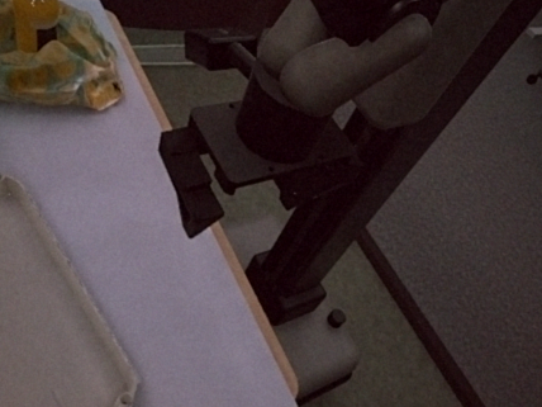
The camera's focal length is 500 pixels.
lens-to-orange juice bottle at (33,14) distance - 66.5 cm
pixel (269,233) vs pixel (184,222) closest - pixel (184,222)
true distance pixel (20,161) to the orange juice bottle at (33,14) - 19.9 cm
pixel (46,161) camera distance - 66.7 cm
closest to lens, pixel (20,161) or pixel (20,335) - pixel (20,335)
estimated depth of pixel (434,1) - 25.9 cm
